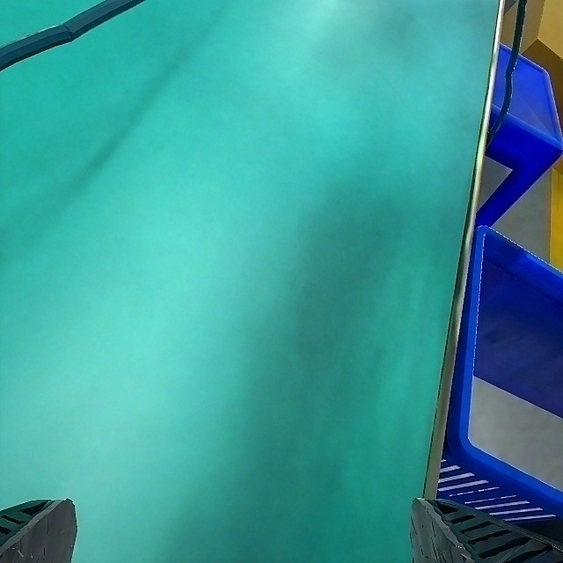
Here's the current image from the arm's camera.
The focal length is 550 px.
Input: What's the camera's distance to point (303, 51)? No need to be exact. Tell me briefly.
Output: The image puts point (303, 51) at a depth of 41 cm.
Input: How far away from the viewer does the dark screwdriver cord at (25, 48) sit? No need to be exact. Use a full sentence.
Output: Along the camera's viewing axis, the dark screwdriver cord at (25, 48) is 16 cm out.
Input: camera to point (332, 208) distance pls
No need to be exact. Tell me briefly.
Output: Point (332, 208) sits 35 cm from the camera.
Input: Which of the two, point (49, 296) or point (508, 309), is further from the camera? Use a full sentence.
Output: When point (49, 296) and point (508, 309) are compared by camera distance, the farther is point (508, 309).
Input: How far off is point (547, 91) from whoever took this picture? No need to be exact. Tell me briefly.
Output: The z-distance from the camera to point (547, 91) is 113 cm.
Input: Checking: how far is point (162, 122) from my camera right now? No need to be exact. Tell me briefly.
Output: Along the camera's viewing axis, point (162, 122) is 32 cm out.
